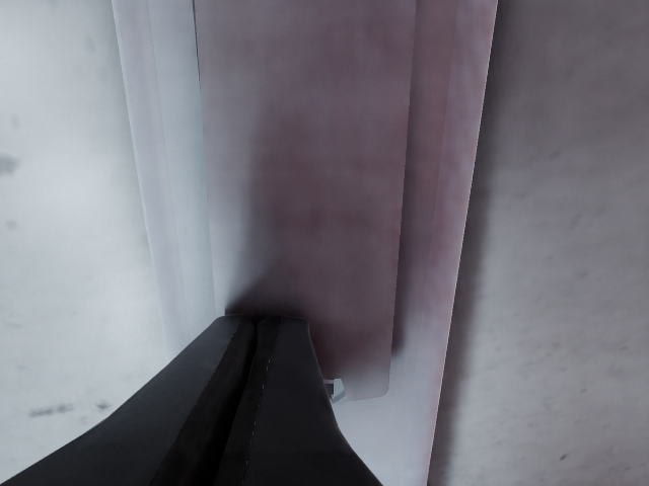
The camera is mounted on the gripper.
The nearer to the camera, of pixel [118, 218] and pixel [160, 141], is pixel [160, 141].
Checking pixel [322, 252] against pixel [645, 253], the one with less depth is pixel [322, 252].
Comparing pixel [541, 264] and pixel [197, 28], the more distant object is pixel [541, 264].
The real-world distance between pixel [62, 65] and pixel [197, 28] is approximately 3.7 centimetres.
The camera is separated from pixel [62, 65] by 9.4 centimetres.
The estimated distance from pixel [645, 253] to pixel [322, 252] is 6.5 centimetres.
